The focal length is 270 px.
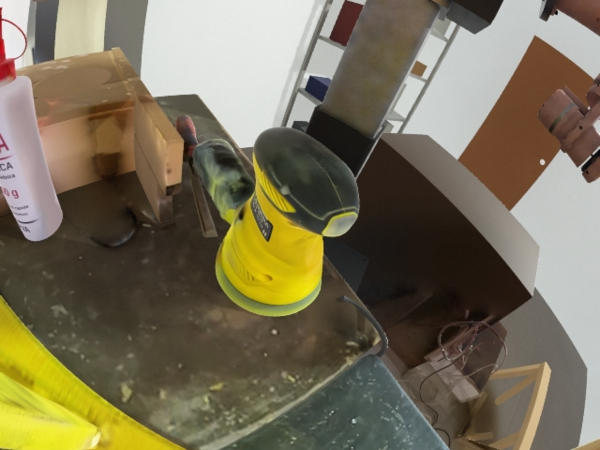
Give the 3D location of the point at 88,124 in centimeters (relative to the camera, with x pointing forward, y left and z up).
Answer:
(22.8, 24.3, 11.6)

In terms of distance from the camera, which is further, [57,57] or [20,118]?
[57,57]

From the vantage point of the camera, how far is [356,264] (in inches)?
41.67

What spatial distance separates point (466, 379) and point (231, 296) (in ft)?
3.715

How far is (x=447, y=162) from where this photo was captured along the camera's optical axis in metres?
1.058

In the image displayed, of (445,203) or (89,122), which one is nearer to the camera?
(89,122)

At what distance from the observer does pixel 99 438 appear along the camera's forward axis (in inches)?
3.87

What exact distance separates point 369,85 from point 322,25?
1.449 metres

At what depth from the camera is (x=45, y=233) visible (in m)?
0.206

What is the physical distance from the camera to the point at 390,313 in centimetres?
109.9

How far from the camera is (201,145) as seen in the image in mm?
335

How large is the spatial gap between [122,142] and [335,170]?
0.908 ft

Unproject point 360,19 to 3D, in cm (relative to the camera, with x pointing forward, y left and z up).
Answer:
(36.8, -10.6, 36.0)

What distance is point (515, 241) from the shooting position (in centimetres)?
80.7

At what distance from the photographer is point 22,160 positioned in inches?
5.70

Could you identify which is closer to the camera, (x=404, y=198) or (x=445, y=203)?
(x=445, y=203)

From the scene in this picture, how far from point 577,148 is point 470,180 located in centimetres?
90.1

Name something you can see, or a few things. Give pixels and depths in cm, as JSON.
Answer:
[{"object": "white glue bottle", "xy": [33, 194], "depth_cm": 17.2}]
